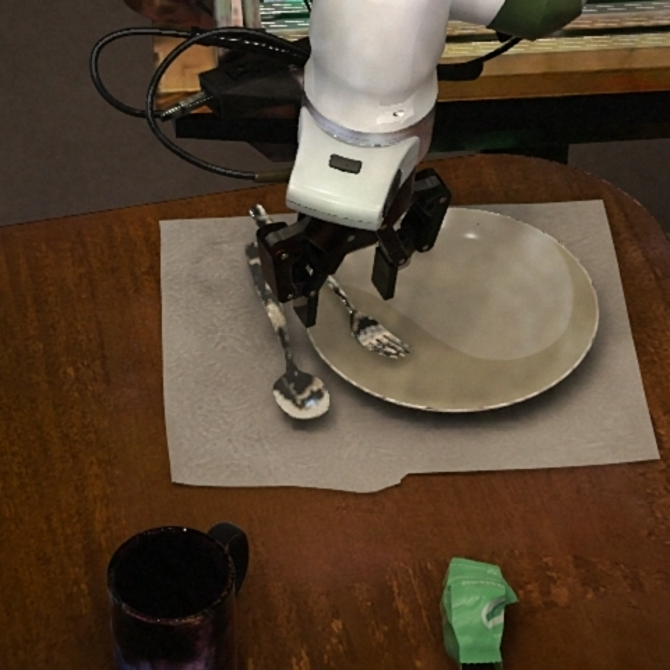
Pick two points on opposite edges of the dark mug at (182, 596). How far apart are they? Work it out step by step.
True span ≈ 8.2 cm
Endpoints: (108, 596), (236, 596)
Span in the image = 236 - 108 = 128 px
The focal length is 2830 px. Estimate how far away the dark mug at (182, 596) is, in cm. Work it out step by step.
Depth = focal length · true span / span in the image = 2830 · 8.2 / 128 = 181.3 cm
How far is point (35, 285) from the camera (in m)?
2.15
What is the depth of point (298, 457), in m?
2.02
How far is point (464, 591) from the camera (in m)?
1.88
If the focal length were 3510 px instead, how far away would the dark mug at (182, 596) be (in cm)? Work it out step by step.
Depth = focal length · true span / span in the image = 3510 · 8.2 / 128 = 224.9 cm
